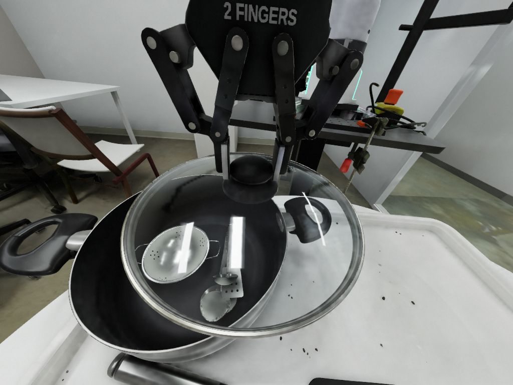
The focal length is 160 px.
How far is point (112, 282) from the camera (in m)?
0.213
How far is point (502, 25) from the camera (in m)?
0.790
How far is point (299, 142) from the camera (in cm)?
54.6
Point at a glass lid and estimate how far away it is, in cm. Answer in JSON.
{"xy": [259, 261], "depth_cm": 11.3}
